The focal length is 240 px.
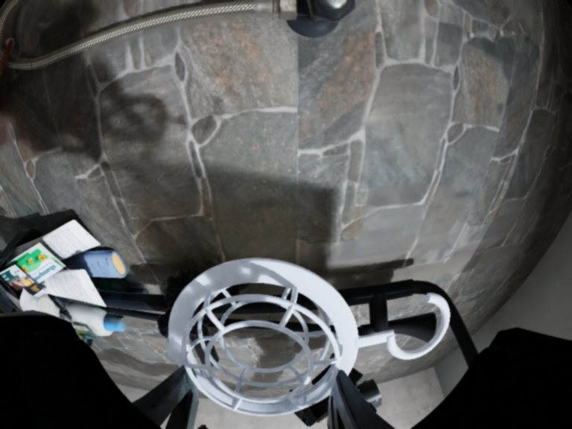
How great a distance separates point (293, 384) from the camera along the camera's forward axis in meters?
0.853

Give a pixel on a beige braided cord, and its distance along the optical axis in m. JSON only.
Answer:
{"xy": [245, 7], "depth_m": 0.131}

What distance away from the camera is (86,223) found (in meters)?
0.283

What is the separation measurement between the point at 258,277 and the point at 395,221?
28.7 cm

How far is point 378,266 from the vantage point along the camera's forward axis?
1.255ft

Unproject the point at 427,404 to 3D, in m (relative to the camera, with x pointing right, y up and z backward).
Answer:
(0.828, -1.116, -0.943)

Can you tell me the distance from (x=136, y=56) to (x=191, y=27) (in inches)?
2.45

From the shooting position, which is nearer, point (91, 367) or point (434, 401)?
point (91, 367)

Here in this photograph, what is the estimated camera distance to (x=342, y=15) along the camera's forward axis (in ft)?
0.388

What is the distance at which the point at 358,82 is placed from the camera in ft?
0.691

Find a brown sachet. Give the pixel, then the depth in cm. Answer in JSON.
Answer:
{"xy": [21, 281], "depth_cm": 21.4}

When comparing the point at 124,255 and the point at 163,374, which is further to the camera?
the point at 163,374

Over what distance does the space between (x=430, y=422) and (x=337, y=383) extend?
93 mm

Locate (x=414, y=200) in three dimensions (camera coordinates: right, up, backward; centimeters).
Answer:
(17.9, 1.9, -30.5)

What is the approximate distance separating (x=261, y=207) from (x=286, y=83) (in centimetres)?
14.6

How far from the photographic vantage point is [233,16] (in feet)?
0.539

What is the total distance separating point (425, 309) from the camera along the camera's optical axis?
1.730 feet

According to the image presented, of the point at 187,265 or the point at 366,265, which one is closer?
the point at 187,265

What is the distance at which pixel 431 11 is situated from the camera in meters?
0.158
